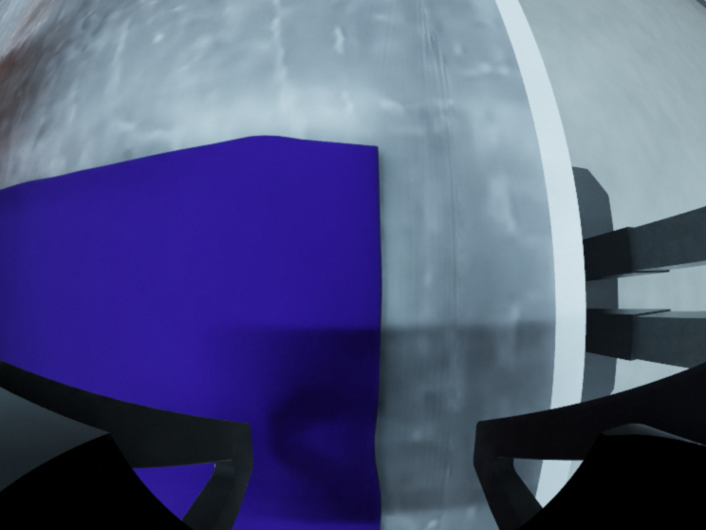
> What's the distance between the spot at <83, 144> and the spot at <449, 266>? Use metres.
0.168 meters
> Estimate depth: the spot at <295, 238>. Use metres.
0.097 meters
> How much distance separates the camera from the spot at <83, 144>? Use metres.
0.108 meters
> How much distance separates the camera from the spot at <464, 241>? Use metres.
0.103 meters
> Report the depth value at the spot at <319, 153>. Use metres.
0.100 meters
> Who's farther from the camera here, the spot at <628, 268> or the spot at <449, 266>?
the spot at <628, 268>
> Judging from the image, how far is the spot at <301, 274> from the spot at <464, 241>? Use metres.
0.053 meters
